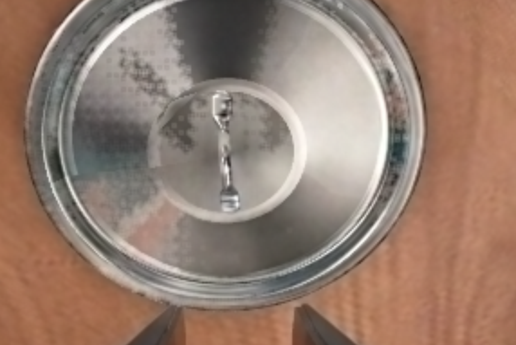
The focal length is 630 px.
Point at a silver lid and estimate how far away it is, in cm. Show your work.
Location: (276, 172)
Endpoints: (23, 127), (427, 127)
Size in the image = 427 - 23 = 404 px
Actual size ≈ 9.9 cm
Distance from the camera = focal length × actual size / size in the image = 630 × 9.9 / 404 = 15.4 cm
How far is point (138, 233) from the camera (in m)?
0.170
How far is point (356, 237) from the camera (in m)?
0.171
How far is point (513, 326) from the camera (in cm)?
18.9
